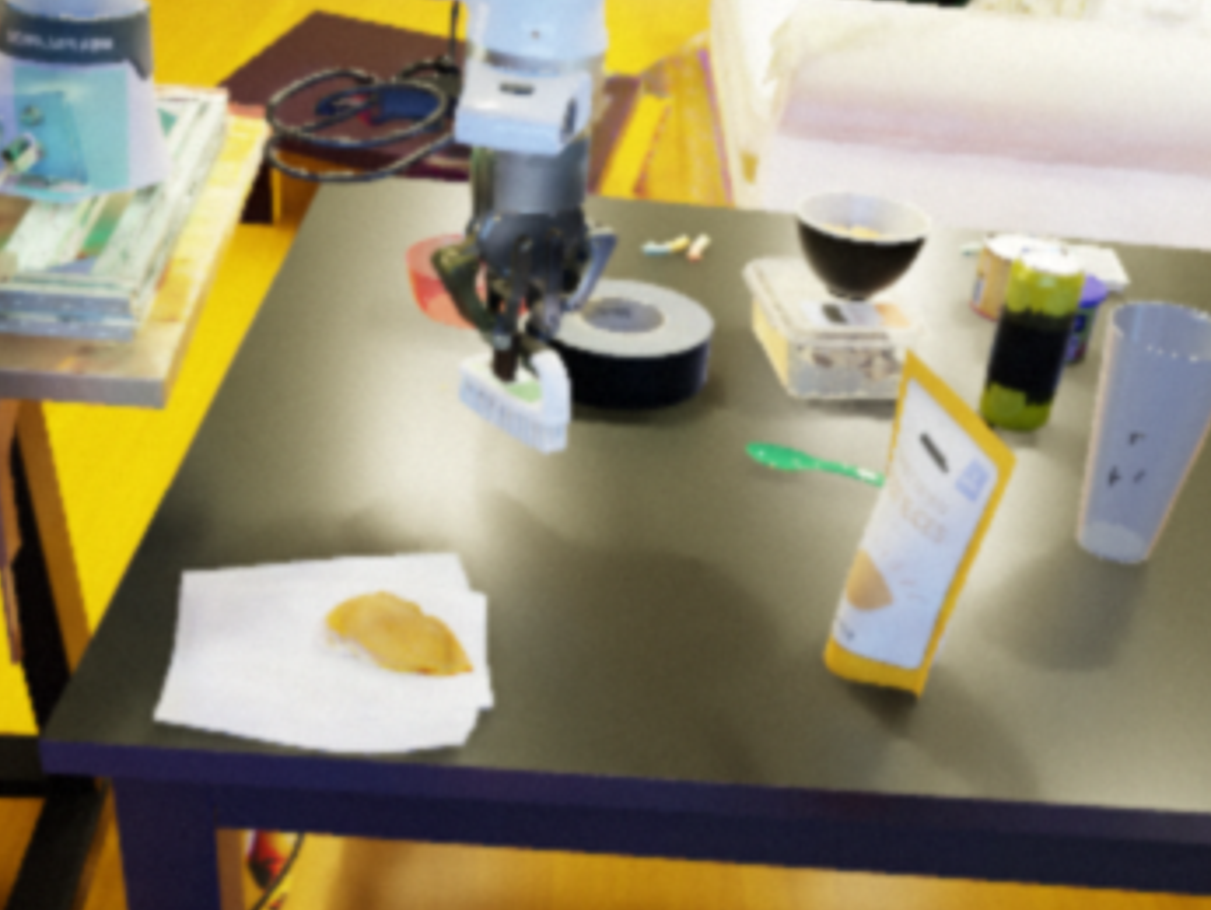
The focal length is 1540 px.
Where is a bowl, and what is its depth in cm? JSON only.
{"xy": [869, 257], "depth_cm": 127.3}
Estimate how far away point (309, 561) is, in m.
1.02
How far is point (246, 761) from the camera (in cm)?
86.8
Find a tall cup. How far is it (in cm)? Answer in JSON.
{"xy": [1184, 348], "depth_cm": 110.2}
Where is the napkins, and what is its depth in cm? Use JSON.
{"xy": [257, 673], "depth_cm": 91.8}
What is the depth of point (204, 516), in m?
1.06
